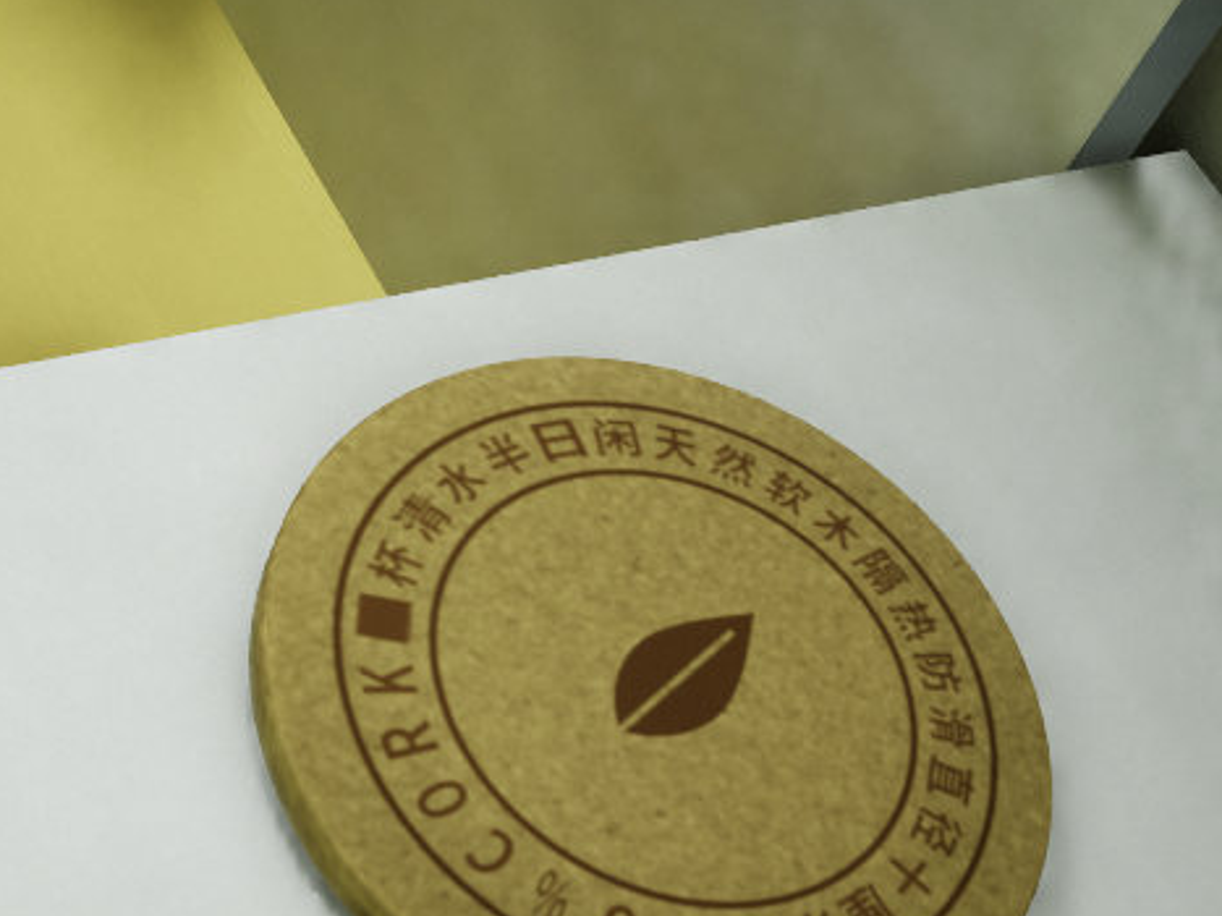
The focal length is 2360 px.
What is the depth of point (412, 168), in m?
0.553
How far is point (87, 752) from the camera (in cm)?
24.8
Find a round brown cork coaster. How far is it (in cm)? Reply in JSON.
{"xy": [663, 870], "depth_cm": 26.1}
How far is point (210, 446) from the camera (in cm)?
27.9
